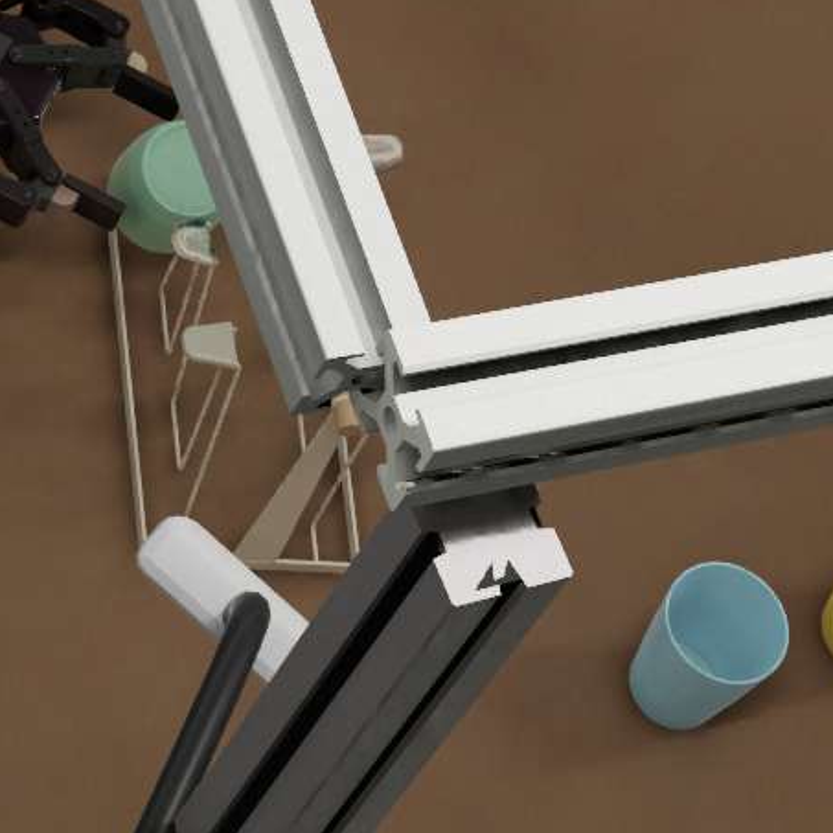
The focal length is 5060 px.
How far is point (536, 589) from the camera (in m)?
1.463
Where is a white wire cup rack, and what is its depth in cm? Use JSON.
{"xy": [284, 519], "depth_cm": 275.1}
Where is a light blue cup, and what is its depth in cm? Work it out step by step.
Position in the image: (686, 681)
Edges: (673, 728), (751, 571)
Size in pixels = sqrt((751 - 673)^2 + (728 - 571)^2) = 175 px
Actual size ≈ 10.2 cm
Depth = focal length * actual size / size in pixels = 5060 * 10.2 / 175 = 294.9 cm
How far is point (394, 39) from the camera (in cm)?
300.2
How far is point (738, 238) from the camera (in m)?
3.011
